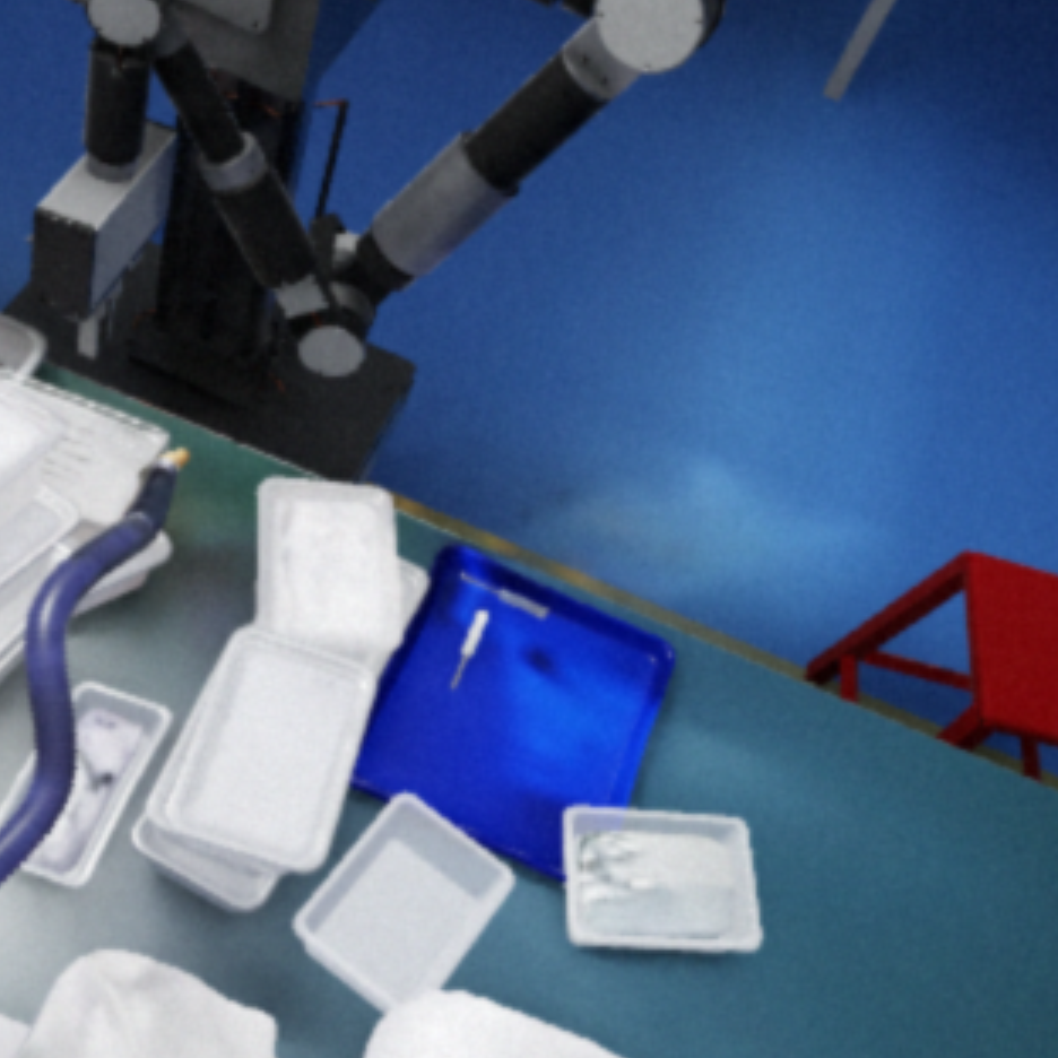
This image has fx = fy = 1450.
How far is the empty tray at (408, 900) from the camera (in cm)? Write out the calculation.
Real size ≈ 14.4 cm
Edges: (344, 983), (460, 833)
Size in pixels = sqrt((460 - 344)^2 + (983 - 833)^2) = 190 px
Distance from the camera = focal length * real size / size in pixels = 1450 * 14.4 / 190 = 109.9 cm
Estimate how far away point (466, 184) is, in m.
1.162
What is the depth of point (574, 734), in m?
1.332
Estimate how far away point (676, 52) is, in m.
1.091
